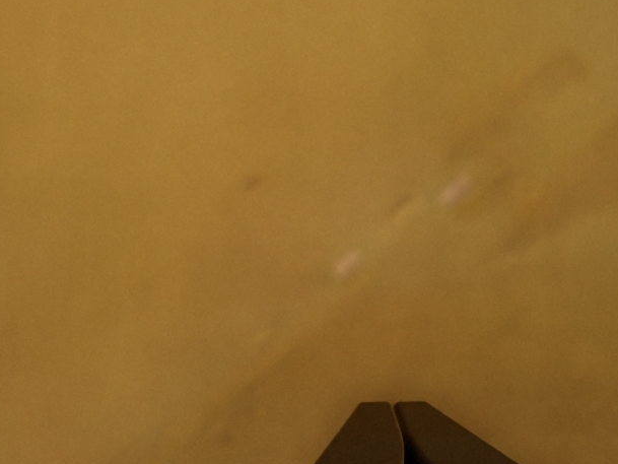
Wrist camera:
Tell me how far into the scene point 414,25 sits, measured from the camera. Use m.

0.147 m

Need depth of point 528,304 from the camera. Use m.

0.143 m

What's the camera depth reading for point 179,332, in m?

0.143 m

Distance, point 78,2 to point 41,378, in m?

0.063 m

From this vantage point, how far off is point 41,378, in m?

0.142 m

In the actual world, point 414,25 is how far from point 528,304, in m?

0.050 m

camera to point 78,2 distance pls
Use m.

0.147 m

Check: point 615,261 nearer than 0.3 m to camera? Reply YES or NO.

YES

